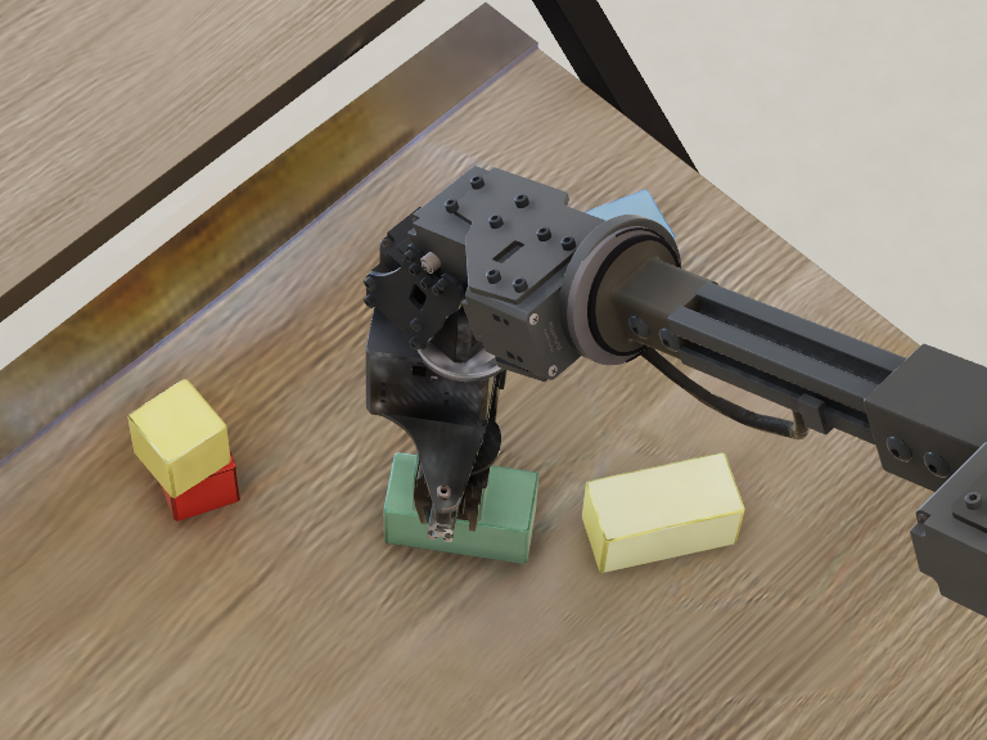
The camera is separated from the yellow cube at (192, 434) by 101.2 cm.
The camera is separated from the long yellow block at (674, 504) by 103.7 cm.
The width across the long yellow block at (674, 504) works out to 4.0 cm.
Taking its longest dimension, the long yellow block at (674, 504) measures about 6.5 cm.
